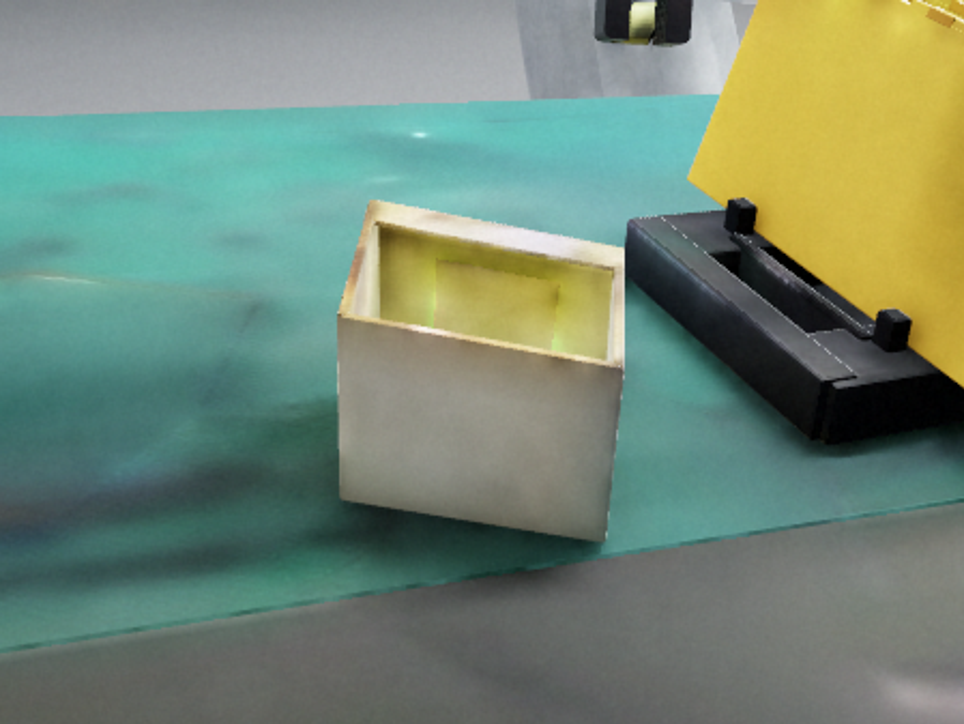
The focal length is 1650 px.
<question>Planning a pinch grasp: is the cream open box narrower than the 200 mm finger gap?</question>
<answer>Yes</answer>
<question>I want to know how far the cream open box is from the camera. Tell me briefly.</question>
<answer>Close to 473 mm.</answer>
